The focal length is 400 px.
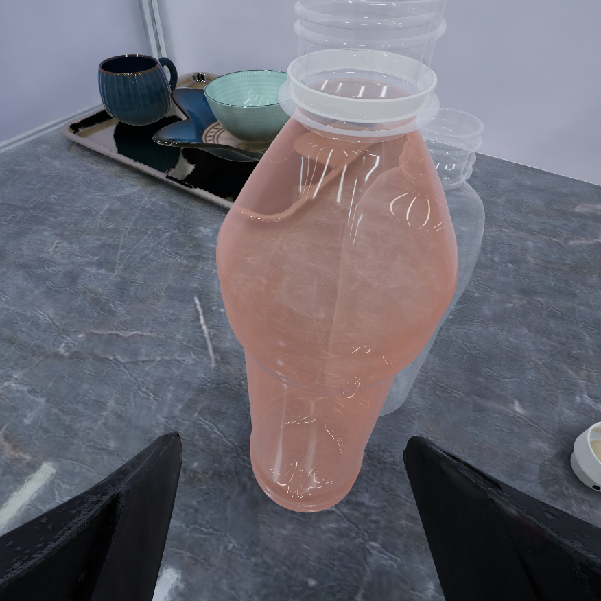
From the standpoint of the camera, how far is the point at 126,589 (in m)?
0.083

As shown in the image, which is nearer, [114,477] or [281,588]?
[114,477]

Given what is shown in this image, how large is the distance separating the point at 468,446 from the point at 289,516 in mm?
114

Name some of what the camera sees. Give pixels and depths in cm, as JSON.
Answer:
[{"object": "orange bottle", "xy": [372, 233], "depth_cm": 8.2}, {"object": "dark blue mug", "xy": [130, 95], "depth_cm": 45.9}]

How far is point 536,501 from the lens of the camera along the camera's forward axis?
8.0 cm

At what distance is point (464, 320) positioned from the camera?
1.024 ft

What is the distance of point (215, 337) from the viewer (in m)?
0.288

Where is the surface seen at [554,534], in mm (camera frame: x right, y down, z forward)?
(41, 38, 67)

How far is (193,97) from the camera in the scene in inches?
19.18

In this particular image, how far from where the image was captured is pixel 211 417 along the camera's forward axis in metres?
0.247

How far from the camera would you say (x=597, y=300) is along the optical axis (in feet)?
1.093

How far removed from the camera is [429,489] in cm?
11.3

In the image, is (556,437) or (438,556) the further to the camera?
(556,437)

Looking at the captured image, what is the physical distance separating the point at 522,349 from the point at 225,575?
243mm

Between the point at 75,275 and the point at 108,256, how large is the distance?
1.25 inches

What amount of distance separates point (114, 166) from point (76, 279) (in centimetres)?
18.3

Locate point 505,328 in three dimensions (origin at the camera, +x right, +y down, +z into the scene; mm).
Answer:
(154, 21, 309)

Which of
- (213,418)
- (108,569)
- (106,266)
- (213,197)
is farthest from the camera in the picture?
(213,197)
